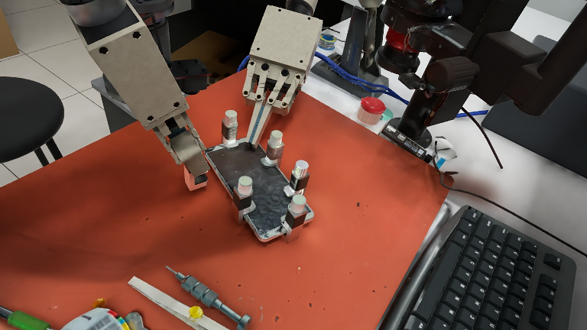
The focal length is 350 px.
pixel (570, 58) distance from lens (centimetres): 33
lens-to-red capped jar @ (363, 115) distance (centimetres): 59
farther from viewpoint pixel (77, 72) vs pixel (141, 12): pixel (77, 72)
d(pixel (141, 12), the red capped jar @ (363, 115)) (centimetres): 38
